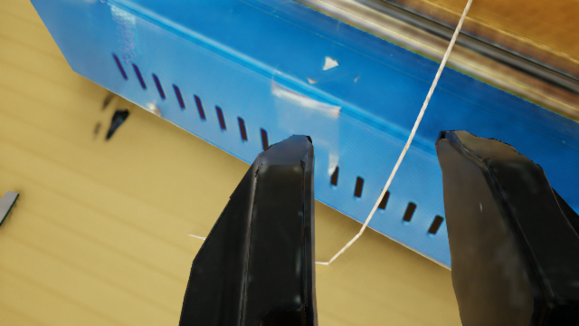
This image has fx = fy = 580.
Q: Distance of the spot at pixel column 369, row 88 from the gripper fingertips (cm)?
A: 6.7 cm
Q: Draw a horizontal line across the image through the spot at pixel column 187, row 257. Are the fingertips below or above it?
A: Above
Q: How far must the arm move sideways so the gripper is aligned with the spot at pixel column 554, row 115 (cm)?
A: Right: 5.9 cm
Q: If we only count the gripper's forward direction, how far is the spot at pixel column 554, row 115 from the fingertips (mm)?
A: 54 mm
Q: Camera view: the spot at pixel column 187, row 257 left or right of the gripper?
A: Left
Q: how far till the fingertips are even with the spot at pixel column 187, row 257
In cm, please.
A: 7.8 cm
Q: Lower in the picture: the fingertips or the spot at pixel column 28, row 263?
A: The spot at pixel column 28, row 263
